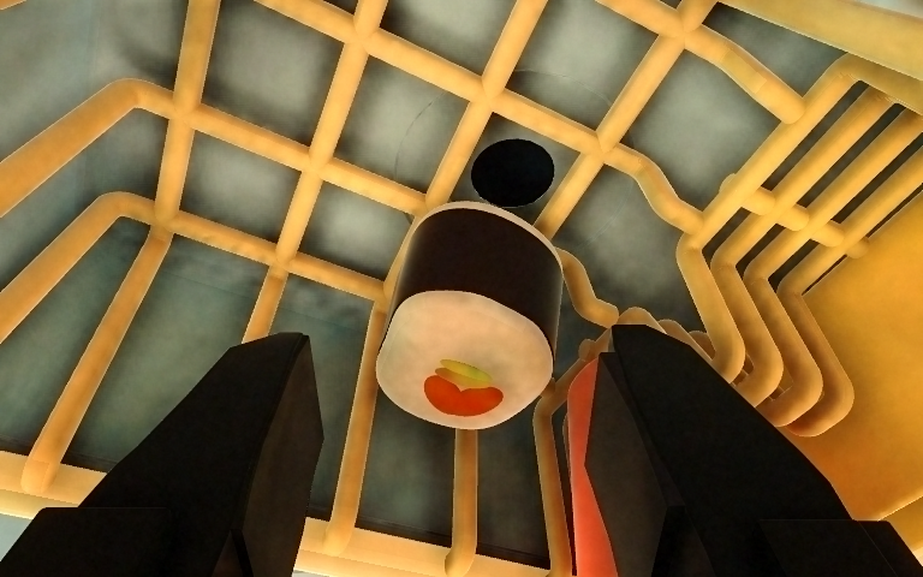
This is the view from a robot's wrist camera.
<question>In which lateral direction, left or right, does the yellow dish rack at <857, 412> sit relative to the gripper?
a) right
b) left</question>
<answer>a</answer>
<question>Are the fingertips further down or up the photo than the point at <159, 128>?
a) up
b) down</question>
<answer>b</answer>
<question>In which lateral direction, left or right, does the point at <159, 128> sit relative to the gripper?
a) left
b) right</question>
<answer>a</answer>
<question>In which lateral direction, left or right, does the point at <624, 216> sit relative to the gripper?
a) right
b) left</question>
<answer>a</answer>
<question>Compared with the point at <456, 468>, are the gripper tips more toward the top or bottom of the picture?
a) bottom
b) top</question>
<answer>b</answer>
